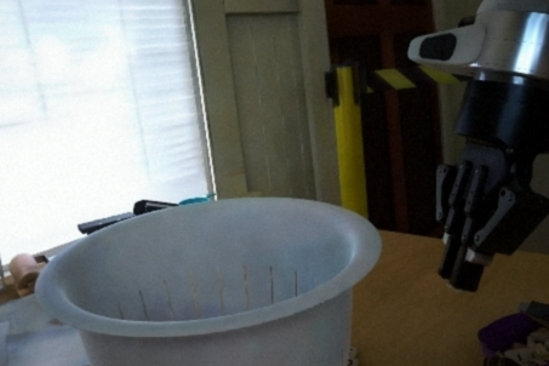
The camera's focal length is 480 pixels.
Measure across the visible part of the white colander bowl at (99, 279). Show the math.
Real size ≈ 21.5 cm
Opposite edges: (35, 290), (352, 290)
Apparent size = 352 - 35 = 317 px
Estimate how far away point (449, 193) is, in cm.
45.9
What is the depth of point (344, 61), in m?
1.639
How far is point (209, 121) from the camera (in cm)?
119.9
